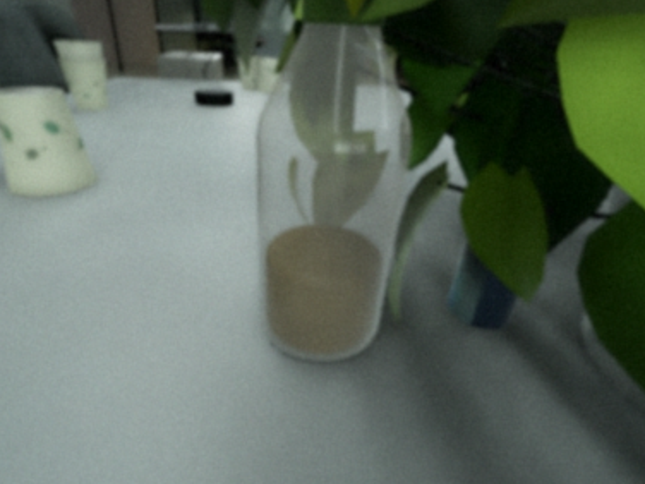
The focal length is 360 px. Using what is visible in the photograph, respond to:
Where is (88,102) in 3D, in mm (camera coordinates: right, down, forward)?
(-430, -255, 641)

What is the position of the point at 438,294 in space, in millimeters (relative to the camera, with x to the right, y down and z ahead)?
(71, 32, 230)

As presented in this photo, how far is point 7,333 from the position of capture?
174mm

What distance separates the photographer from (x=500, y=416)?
158 mm

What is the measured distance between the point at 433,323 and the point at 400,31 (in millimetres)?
147

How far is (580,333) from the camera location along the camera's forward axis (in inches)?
8.17

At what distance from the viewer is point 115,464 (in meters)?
0.13

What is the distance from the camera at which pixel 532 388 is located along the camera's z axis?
0.17m

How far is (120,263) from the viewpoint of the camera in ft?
0.77

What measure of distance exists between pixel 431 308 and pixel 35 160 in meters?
0.34

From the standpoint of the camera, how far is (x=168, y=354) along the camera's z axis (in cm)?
17.2

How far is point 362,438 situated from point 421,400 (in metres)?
0.03

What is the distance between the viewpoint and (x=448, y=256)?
272 mm

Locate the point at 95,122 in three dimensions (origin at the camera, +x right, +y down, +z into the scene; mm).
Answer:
(-370, -193, 569)

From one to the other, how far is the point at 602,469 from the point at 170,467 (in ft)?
0.52

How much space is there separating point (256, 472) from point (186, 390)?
4.8 centimetres

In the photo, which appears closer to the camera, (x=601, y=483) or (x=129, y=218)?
(x=601, y=483)

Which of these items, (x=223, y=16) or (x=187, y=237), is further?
(x=223, y=16)

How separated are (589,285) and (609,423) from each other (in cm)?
6.5

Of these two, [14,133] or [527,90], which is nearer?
[527,90]

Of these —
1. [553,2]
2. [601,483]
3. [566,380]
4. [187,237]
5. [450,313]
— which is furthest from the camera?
[187,237]

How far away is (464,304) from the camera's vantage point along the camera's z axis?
0.20 m

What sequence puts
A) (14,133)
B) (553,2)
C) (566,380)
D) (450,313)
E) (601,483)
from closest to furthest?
(553,2) < (601,483) < (566,380) < (450,313) < (14,133)
